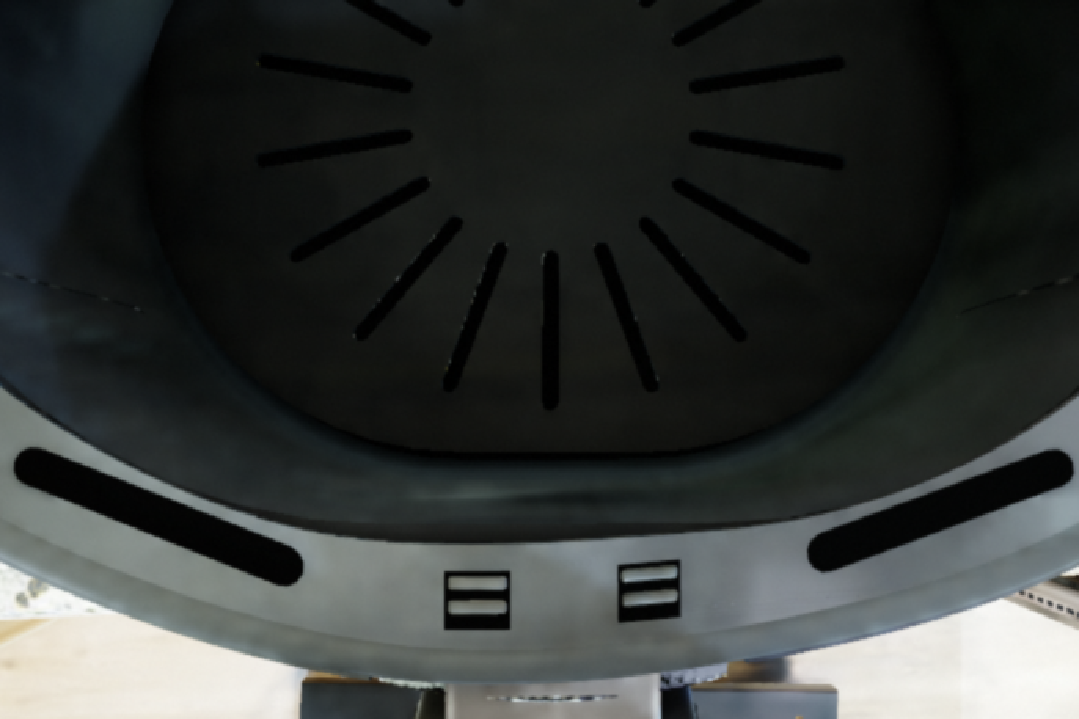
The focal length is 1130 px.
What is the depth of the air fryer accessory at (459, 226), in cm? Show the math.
Actual span: about 19.7 cm
Opposite edges: (154, 226), (945, 226)
Span in the image = 945 - 154 = 791 px
Distance = focal length * actual span / span in the image = 1130 * 19.7 / 791 = 28.1 cm
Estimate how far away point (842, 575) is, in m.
0.16
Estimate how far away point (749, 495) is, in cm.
20.0
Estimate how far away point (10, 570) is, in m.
0.51
